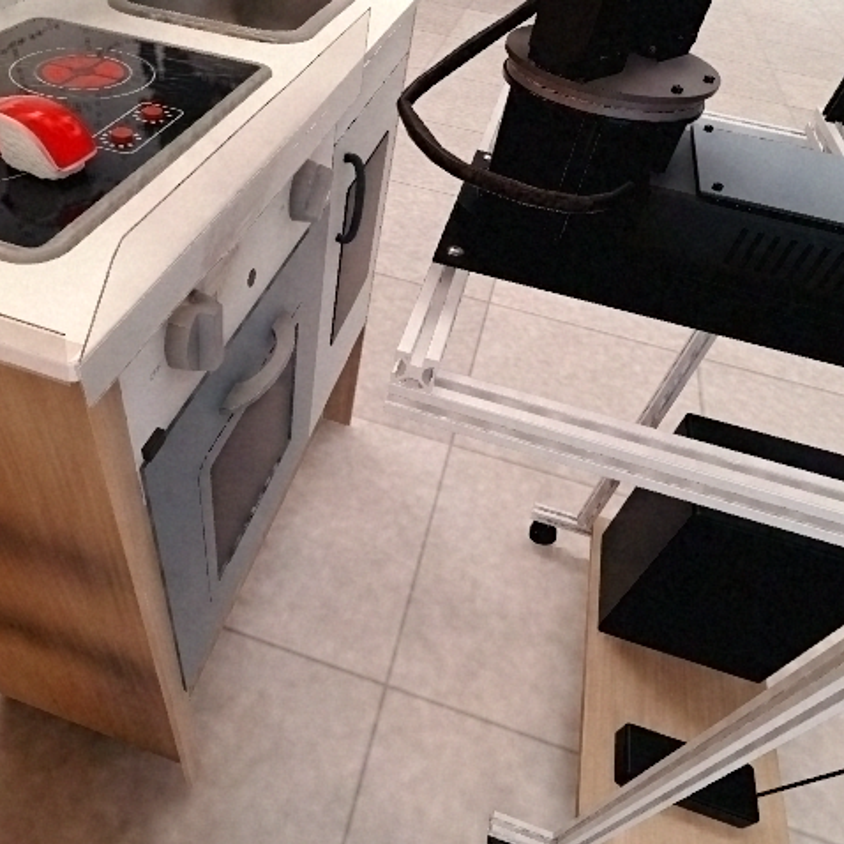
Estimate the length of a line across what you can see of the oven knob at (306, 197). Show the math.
True size ~ 4.3 cm
Edges: (299, 222), (317, 162)
Apparent size = sqrt((317 - 299)**2 + (222 - 162)**2) = 63 px
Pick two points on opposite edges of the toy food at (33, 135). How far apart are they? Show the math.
True size ~ 4.2 cm
Edges: (7, 163), (62, 107)
Apparent size = sqrt((62 - 7)**2 + (163 - 107)**2) = 78 px
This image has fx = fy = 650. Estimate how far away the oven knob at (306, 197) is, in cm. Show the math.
Depth = focal length * true size / apparent size = 650 * 4.3 / 63 = 44.4 cm
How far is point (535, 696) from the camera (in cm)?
87.3
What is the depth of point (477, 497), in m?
1.094
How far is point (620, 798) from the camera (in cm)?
57.3
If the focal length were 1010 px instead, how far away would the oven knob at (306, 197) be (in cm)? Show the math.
Depth = focal length * true size / apparent size = 1010 * 4.3 / 63 = 68.9 cm
